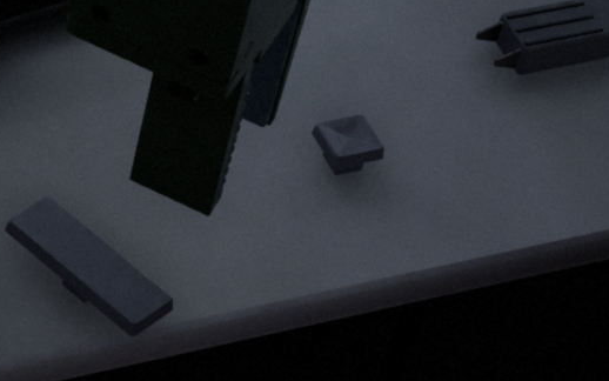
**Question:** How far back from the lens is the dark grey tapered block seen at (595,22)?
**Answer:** Approximately 958 millimeters.

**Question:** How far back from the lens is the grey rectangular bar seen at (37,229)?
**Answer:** Approximately 850 millimeters.

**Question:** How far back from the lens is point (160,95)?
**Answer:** Approximately 809 millimeters.

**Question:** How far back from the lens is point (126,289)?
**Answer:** Approximately 842 millimeters.

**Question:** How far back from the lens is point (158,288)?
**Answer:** Approximately 845 millimeters.

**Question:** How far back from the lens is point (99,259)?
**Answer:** Approximately 848 millimeters.

